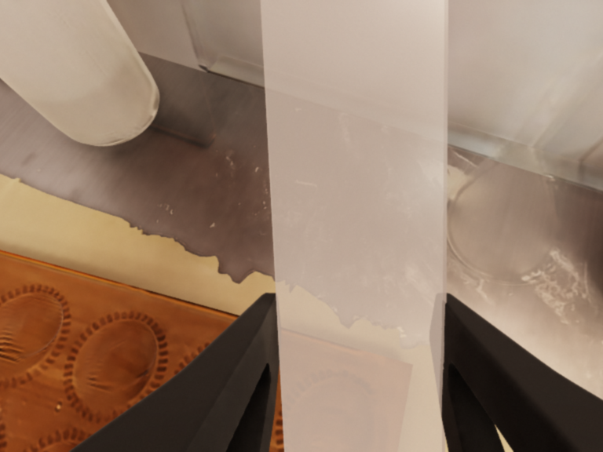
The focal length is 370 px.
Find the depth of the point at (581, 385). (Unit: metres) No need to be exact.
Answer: 0.21m
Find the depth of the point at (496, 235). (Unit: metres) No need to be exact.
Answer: 0.25m
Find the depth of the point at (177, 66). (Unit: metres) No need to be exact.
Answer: 0.35m
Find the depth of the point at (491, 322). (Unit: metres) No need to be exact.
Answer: 0.23m
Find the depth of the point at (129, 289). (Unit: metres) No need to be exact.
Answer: 0.24m
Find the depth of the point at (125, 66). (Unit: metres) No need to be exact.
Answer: 0.28m
